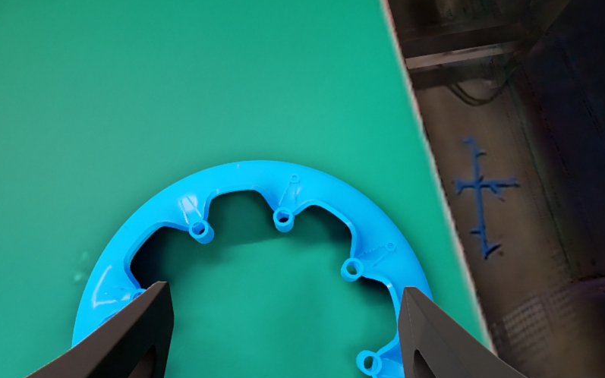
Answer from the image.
So which is further, pixel (470, 352) or pixel (257, 173)? Answer: pixel (257, 173)
Pixel (159, 305): less than 0.06 metres from camera? Answer: no
What's the camera depth reading for pixel (194, 228)? In m, please. A rough figure will do. Number only. Answer: 0.18
how far apart the blue plastic ring at (285, 188) and pixel (273, 171)
In m, please. A rough figure will do. Number only. Answer: 0.01
How much distance separates the camera from the blue plastic ring at (285, 188)? In m, please. A rough figure will do. Number only. Answer: 0.18
Tell me the distance from the camera to pixel (112, 309). In m, please. A rough figure will do. Number only. Answer: 0.17
Along the viewing direction, how far away is pixel (348, 280)? In m, please. A rough figure will do. Number only. Answer: 0.18
I need the actual distance from pixel (112, 309) to pixel (257, 173), not the on-screen one. In m, please. A rough figure will do. Number only. Answer: 0.08
